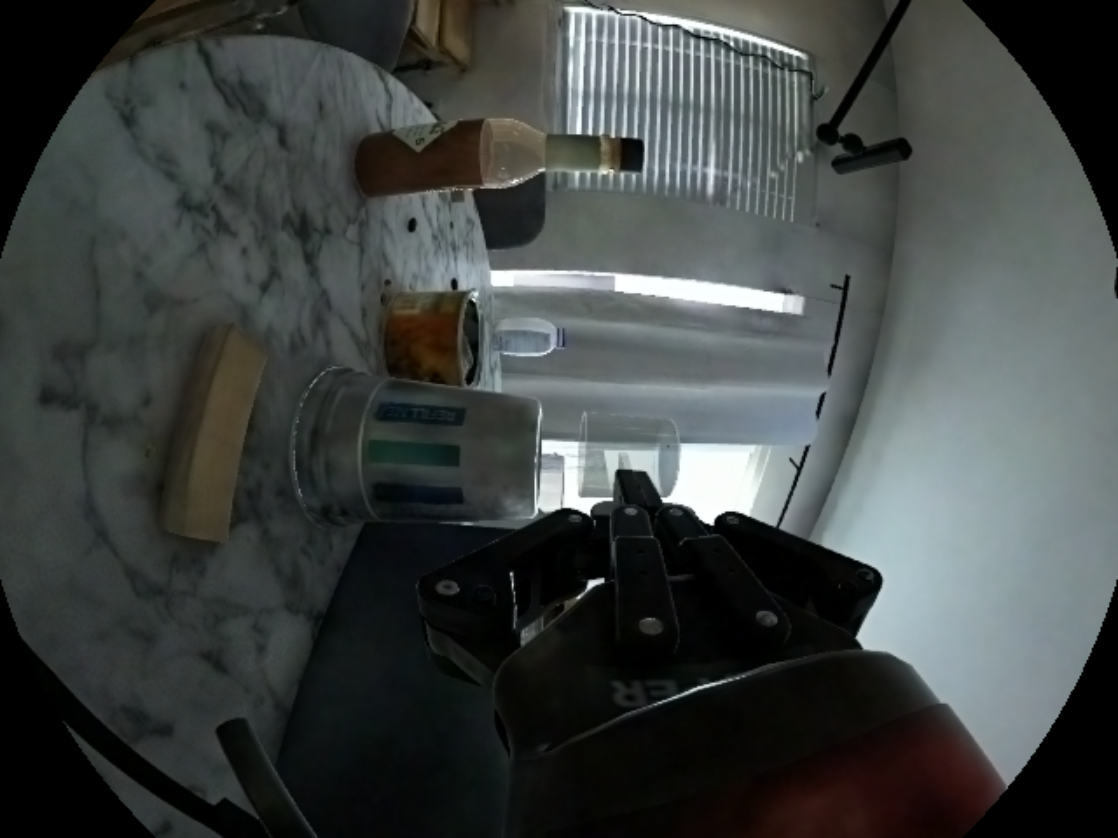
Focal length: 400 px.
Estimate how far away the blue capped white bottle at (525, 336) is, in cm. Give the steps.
Real span ≈ 12.1 cm
Endpoints: (492, 336), (557, 336)
Span in the image = 557 - 492 = 65 px
Distance from the camera = focal length × real span / span in the image = 400 × 12.1 / 65 = 74.5 cm
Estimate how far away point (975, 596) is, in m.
0.872
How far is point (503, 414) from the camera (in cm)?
18.7
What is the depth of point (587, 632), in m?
0.074
